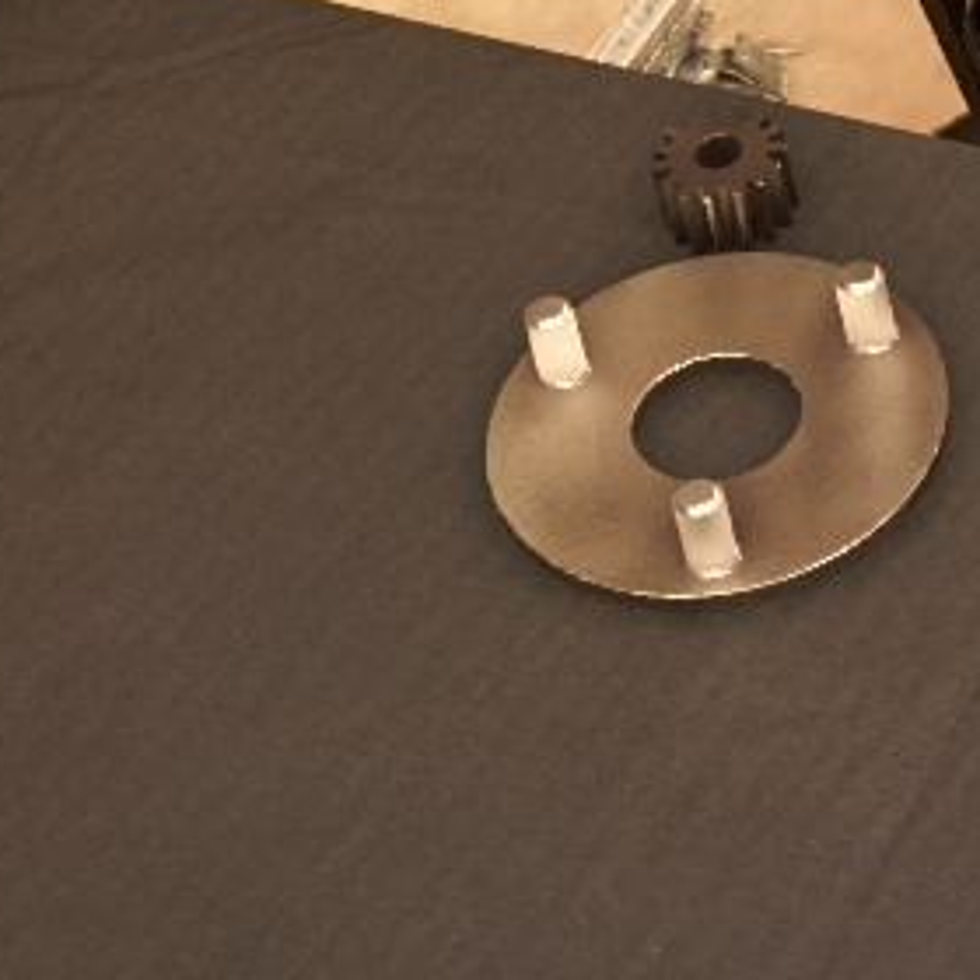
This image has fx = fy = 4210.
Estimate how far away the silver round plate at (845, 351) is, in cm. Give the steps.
Physical span ≈ 13.9 cm
Opposite edges: (486, 432), (952, 432)
Span in pixels = 952 − 486 = 466 px
Depth = focal length × physical span ÷ span in pixels = 4210 × 13.9 ÷ 466 = 125.6 cm
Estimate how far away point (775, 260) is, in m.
1.275
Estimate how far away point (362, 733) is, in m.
1.174
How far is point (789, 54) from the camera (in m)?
2.603
